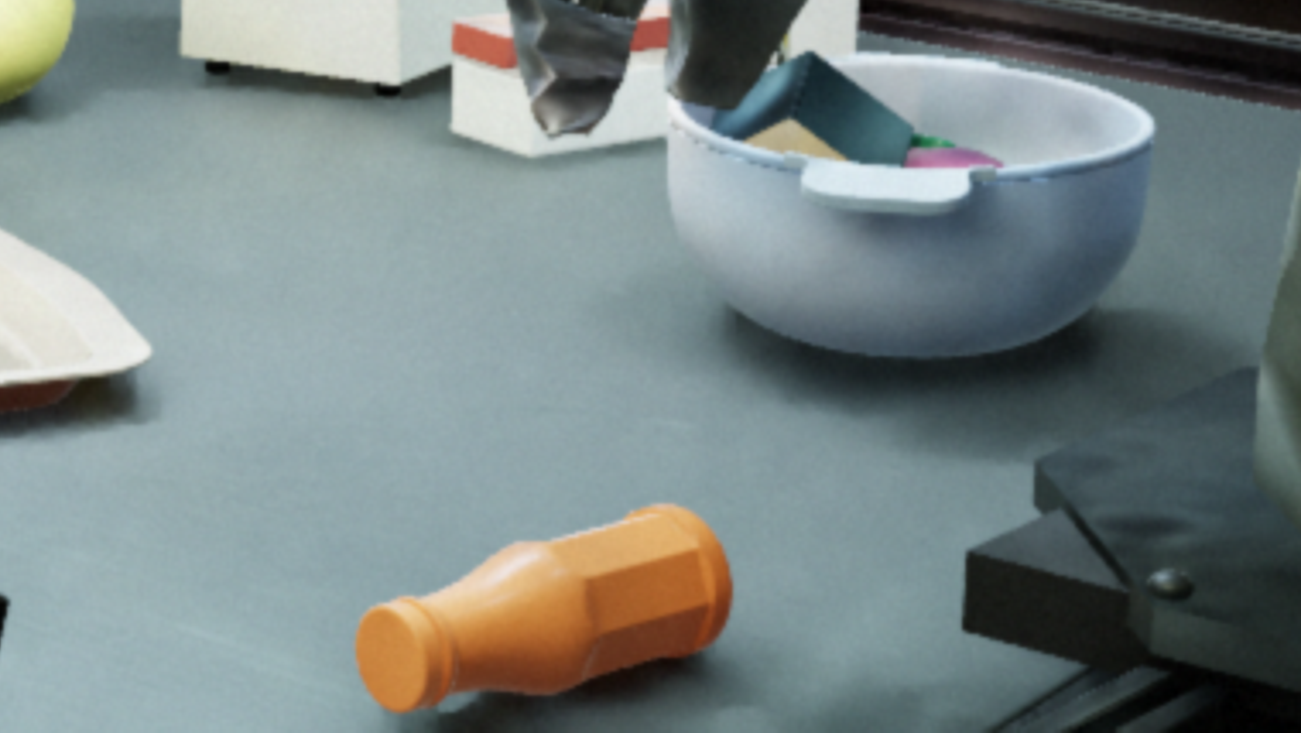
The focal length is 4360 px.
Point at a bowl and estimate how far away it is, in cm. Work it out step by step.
Location: (830, 258)
Edge pixels: (671, 205), (1146, 205)
Apparent size = 1146 - 671 = 475 px
Real size ≈ 11.3 cm
Distance from the camera = focal length × real size / apparent size = 4360 × 11.3 / 475 = 103.7 cm
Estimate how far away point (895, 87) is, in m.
1.120
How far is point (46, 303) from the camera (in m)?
1.029
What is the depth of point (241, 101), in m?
1.296
